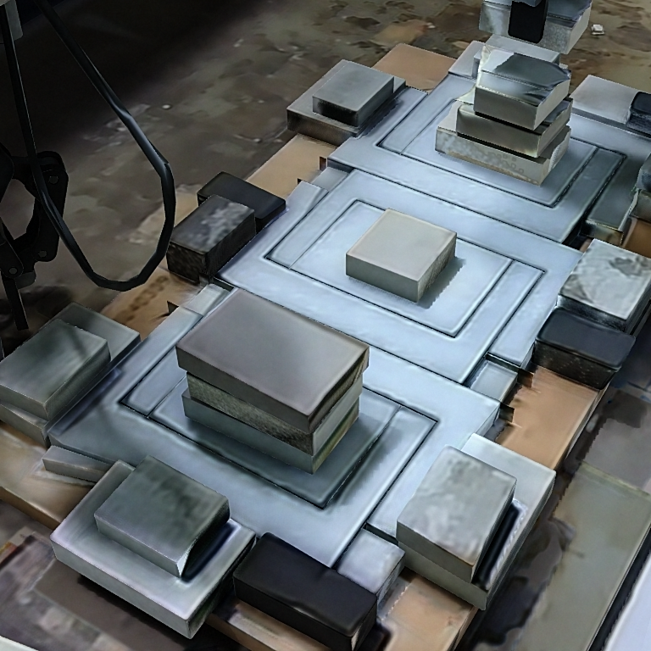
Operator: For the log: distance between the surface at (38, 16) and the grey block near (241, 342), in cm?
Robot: 54.1
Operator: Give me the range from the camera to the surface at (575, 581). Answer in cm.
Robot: 51.5
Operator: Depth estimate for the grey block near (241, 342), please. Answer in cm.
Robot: 52.1
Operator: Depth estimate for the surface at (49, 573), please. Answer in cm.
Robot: 52.1
